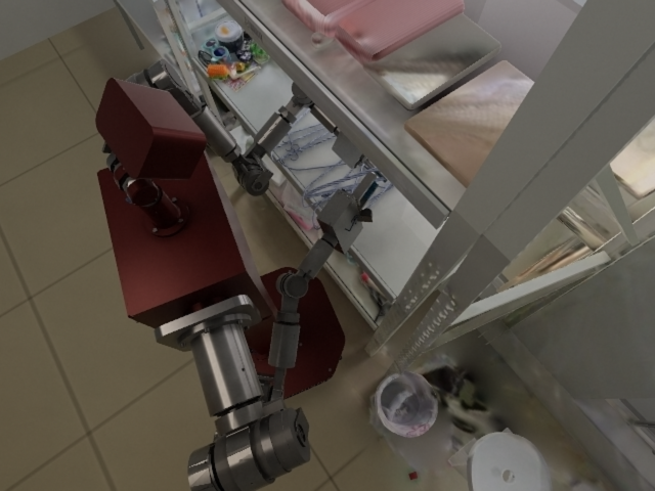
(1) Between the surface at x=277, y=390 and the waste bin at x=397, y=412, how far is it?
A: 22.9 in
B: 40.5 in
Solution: B: 40.5 in
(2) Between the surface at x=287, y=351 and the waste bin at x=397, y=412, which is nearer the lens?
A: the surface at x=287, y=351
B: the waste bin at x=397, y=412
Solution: A: the surface at x=287, y=351
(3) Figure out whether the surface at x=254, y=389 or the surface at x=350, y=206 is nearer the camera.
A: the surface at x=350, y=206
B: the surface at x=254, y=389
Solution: B: the surface at x=254, y=389
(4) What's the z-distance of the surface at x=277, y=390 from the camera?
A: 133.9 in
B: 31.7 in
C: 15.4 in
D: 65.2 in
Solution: B: 31.7 in
